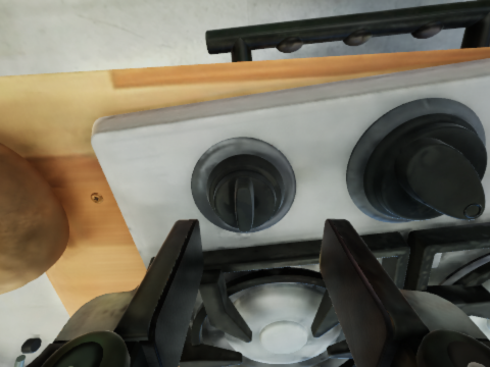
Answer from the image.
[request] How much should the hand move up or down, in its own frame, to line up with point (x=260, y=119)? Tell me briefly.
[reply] You'd move 3.5 cm up.
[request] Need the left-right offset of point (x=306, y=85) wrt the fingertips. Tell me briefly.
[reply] Around 2.2 cm right.
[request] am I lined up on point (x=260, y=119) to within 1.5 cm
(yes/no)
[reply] no
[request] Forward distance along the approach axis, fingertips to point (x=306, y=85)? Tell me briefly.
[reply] Approximately 4.9 cm.
